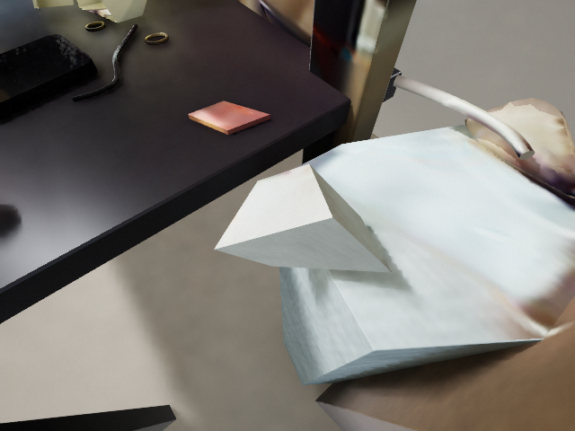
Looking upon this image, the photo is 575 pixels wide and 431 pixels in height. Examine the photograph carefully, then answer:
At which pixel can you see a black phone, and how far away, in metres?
[21,65], 0.225 metres

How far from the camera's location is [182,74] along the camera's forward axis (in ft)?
0.781

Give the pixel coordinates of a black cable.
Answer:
(108,88)

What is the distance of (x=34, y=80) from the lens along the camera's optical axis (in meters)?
0.214

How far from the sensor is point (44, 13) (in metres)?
0.291

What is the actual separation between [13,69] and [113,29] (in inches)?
3.81

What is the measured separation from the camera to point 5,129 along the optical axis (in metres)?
0.202

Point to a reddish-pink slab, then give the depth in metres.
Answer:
(214,117), 0.205 metres

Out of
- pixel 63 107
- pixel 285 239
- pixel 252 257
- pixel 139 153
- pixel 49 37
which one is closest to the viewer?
pixel 285 239

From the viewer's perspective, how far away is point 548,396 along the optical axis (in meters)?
0.107

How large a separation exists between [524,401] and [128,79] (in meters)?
0.316

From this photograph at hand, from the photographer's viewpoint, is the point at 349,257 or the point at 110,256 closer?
the point at 349,257

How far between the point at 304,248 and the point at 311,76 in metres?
0.168

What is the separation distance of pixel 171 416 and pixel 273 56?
32.20 inches

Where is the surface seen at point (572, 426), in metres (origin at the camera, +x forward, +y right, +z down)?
(0.089, 0.088, 0.066)

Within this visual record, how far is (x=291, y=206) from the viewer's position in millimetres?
132

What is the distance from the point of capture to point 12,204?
16.9 centimetres

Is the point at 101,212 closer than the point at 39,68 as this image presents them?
Yes

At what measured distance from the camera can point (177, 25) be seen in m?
0.281

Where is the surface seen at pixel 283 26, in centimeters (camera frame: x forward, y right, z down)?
(27.4, -0.4, -18.1)

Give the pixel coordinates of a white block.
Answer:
[303, 231]
